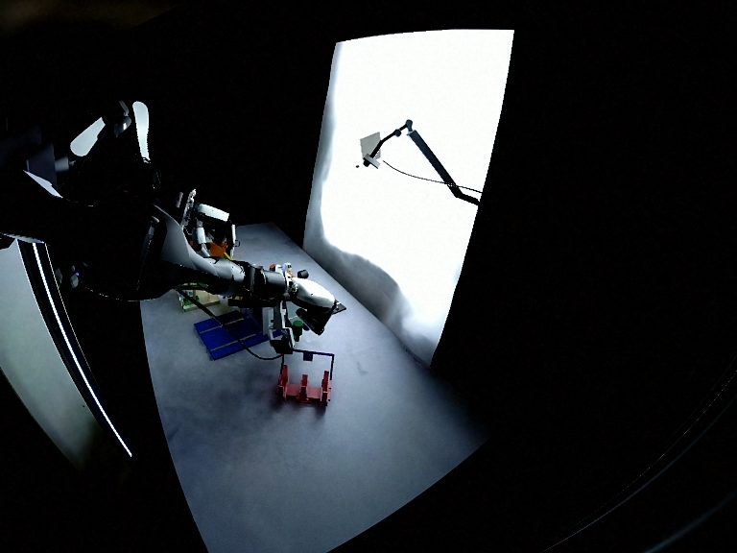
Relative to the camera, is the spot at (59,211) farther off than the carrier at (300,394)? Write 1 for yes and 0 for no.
0
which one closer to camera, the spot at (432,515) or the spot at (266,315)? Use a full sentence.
Of the spot at (266,315) and the spot at (432,515), the one nearer the lens is the spot at (266,315).
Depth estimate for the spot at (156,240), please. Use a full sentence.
In camera coordinates, the spot at (156,240) has a depth of 0.334 meters.
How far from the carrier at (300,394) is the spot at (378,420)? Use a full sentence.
The vector from the spot at (378,420) to the carrier at (300,394) has a length of 0.162 meters.
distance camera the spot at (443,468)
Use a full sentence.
Relative to the camera, the spot at (443,468) sits at a depth of 0.531 meters.
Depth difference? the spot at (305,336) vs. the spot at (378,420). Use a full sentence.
The distance from the camera to the spot at (305,336) exceeds that to the spot at (378,420) by 0.182 meters.
